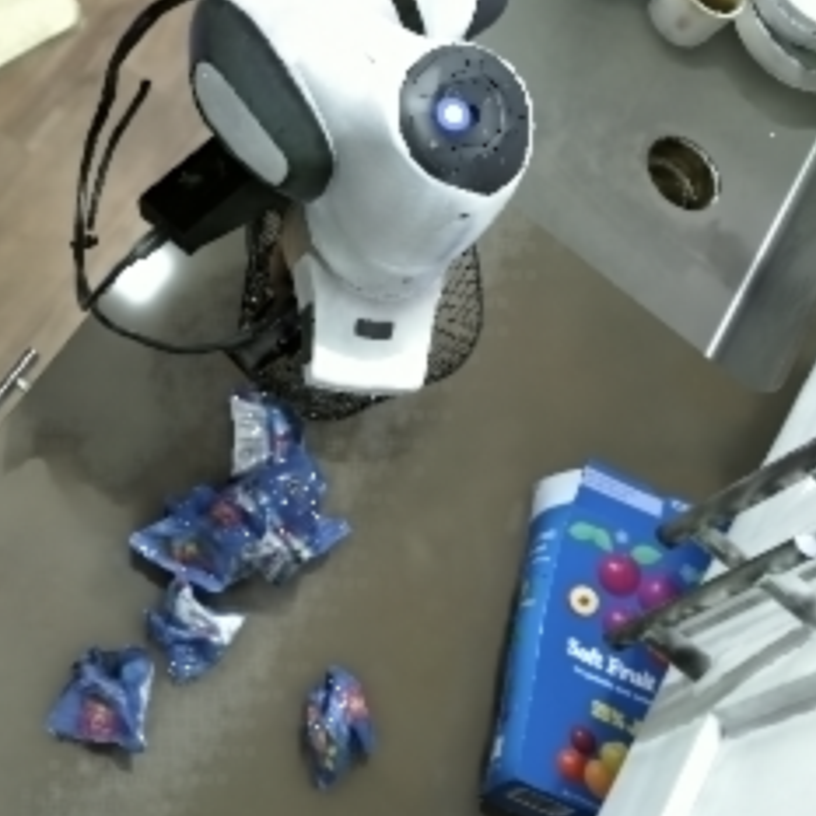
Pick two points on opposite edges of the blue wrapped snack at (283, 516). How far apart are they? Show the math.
Real span ~ 6.8 cm
Opposite edges: (255, 473), (309, 556)
Apparent span = sqrt((309 - 255)**2 + (556 - 473)**2) = 99 px
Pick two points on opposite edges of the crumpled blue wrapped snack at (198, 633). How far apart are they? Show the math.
Real span ~ 5.4 cm
Opposite edges: (164, 599), (223, 657)
Apparent span = sqrt((223 - 164)**2 + (657 - 599)**2) = 83 px
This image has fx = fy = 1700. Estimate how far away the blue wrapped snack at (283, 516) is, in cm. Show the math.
Depth = focal length * real span / apparent span = 1700 * 6.8 / 99 = 116.8 cm
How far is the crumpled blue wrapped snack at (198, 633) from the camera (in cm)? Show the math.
Depth = focal length * real span / apparent span = 1700 * 5.4 / 83 = 110.6 cm
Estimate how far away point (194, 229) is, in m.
0.92
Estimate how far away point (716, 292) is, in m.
1.66
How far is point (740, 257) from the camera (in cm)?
169.0
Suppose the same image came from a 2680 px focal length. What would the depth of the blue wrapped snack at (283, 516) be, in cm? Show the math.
Depth = focal length * real span / apparent span = 2680 * 6.8 / 99 = 184.1 cm
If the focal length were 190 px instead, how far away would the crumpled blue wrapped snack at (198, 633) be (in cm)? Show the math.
Depth = focal length * real span / apparent span = 190 * 5.4 / 83 = 12.4 cm
